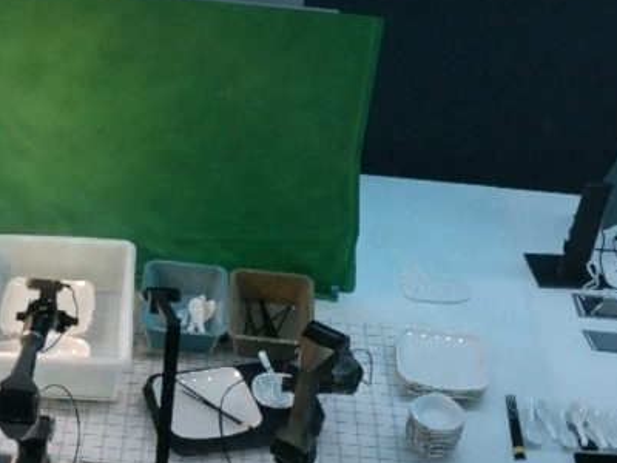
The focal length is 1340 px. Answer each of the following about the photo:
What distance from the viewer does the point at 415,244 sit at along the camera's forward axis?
405.1cm

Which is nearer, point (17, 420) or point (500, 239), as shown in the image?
point (17, 420)

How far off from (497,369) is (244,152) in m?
0.89

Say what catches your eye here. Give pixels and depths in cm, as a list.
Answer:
- monitor stand [546,273]: 399.1 cm
- plate [414,344]: 358.0 cm
- brown bin [246,283]: 368.0 cm
- dish [432,414]: 329.0 cm

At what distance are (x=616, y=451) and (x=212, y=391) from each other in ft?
3.37

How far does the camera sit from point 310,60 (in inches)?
132.49

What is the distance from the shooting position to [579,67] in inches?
164.51

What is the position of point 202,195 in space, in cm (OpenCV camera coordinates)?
(-28.4, -9.8, 358.3)

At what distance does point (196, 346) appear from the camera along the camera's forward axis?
3.47 metres

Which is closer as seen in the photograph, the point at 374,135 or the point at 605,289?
the point at 605,289

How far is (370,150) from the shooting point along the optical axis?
4.33 meters

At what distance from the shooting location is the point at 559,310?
3.87 m

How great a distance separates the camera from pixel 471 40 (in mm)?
4118

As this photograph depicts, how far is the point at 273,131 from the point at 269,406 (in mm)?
710

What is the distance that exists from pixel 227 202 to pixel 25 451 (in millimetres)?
938

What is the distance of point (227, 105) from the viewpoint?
3.43 meters

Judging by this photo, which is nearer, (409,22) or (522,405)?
(522,405)

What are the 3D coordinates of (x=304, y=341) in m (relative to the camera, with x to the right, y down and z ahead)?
(-0.009, 0.243, 2.946)
